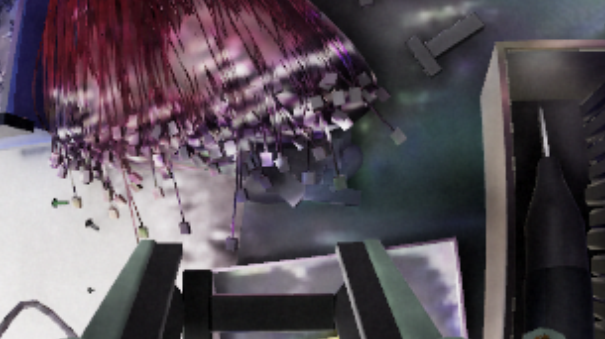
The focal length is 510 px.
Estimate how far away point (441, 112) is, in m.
0.259
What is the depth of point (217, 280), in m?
0.284
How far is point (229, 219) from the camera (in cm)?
29.1
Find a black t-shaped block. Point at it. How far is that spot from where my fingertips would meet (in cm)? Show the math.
Where the fingertips would meet: at (259, 273), depth ~ 14.3 cm
Black t-shaped block: at (288, 308), depth ~ 14.0 cm
Forward = object depth - fingertip depth = 14.0 - 14.3 = -0.3 cm
Right of the fingertips ~ 0.8 cm
Down from the fingertips ~ 0.9 cm
Total distance = sqrt(forward**2 + right**2 + down**2) = sqrt((-0.3)**2 + 0.8**2 + 0.9**2) = 1.2 cm
